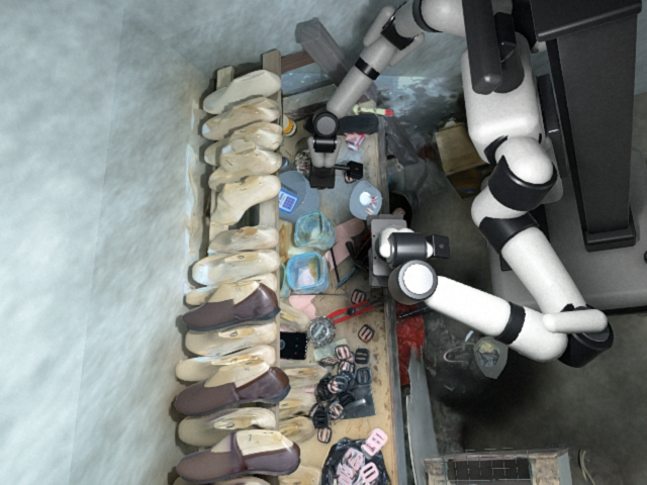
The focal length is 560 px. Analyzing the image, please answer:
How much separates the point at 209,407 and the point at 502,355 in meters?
1.018

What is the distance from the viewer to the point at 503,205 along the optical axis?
942 millimetres

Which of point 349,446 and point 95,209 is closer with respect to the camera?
point 95,209

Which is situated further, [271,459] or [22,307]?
[271,459]

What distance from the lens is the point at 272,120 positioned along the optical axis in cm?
149.9

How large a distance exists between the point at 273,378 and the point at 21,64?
2.748ft

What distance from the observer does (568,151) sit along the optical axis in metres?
1.097

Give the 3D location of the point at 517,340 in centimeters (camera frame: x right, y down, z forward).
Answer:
(28.9, 14.6, 83.8)

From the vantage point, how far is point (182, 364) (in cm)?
138.2

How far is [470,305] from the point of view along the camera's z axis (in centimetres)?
83.3

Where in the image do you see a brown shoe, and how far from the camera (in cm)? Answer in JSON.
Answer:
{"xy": [217, 314], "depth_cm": 130.5}

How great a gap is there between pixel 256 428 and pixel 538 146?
808 millimetres

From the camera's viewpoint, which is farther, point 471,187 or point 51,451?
point 471,187

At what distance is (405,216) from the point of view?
81.29 inches

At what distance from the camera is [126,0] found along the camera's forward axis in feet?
4.686

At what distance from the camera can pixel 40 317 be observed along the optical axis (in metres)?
1.092

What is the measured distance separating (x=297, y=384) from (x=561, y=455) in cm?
68.9

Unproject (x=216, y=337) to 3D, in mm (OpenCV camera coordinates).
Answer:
(-250, 224, 1315)

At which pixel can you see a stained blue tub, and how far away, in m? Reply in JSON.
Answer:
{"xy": [306, 227], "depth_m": 1.645}
